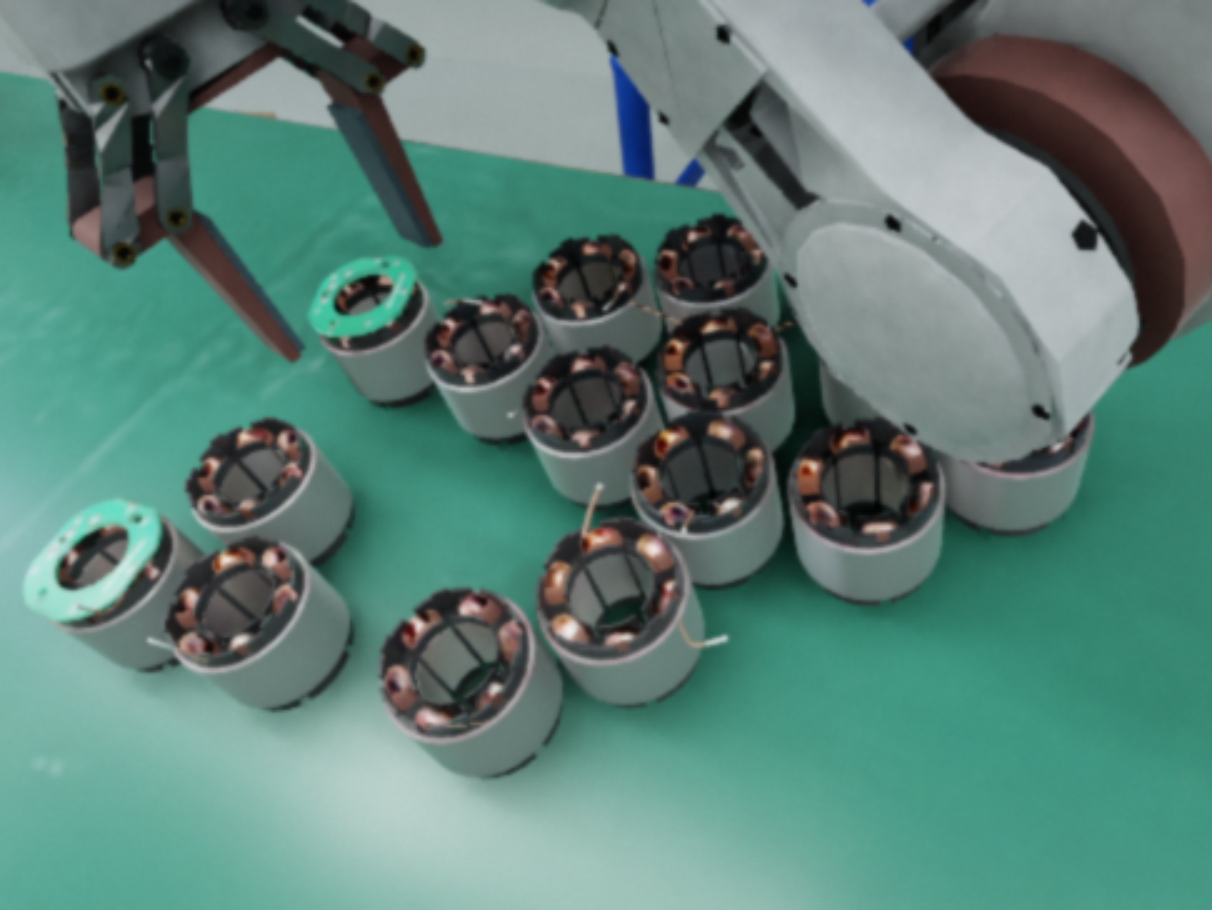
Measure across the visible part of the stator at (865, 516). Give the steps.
Physical span ≈ 5.5 cm
Endpoints: (865, 418), (865, 604)
Span in pixels = 604 - 418 = 186 px
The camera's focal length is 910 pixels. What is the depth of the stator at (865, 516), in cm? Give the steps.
Distance = focal length * physical span / span in pixels = 910 * 5.5 / 186 = 26.9 cm
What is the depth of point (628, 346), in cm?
34.2
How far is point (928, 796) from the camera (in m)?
0.240
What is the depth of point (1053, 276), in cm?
14.1
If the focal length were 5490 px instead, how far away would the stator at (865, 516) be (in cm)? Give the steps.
Distance = focal length * physical span / span in pixels = 5490 * 5.5 / 186 = 162.3 cm
